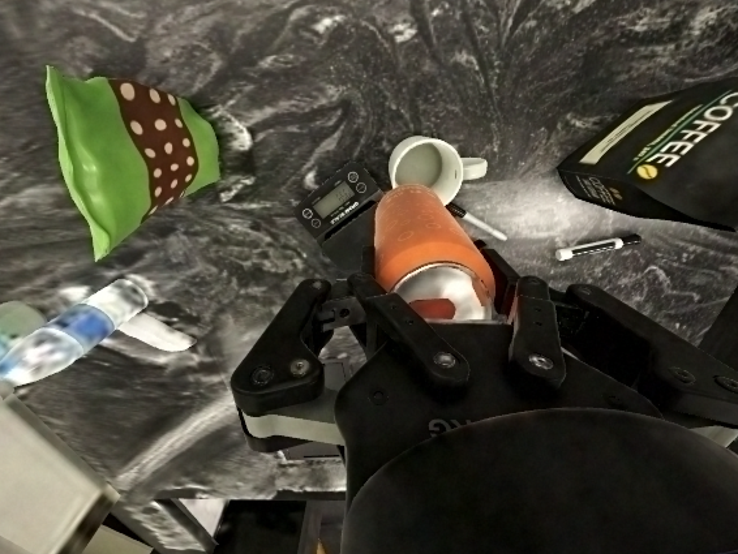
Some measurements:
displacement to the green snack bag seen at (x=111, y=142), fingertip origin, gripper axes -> 265 millimetres left / 61 millimetres up / 103 millimetres forward
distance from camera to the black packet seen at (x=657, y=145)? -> about 275 millimetres
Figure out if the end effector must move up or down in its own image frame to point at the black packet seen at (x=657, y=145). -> up
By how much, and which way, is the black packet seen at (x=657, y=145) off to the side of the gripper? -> 256 millimetres right
